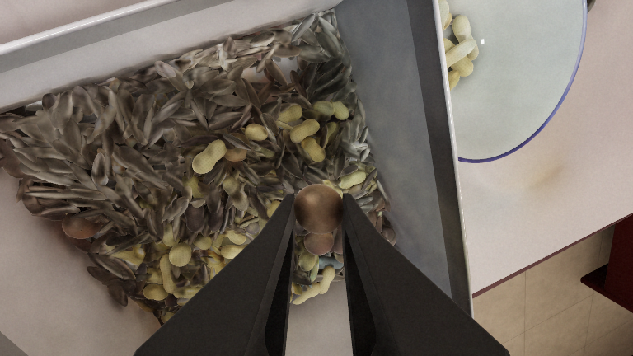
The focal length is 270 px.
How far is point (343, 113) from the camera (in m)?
0.210
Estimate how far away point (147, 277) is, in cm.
19.8
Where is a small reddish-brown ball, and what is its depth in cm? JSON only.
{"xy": [319, 210], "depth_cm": 10.5}
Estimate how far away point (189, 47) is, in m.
0.161
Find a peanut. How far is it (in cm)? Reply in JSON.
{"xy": [200, 165], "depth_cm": 16.7}
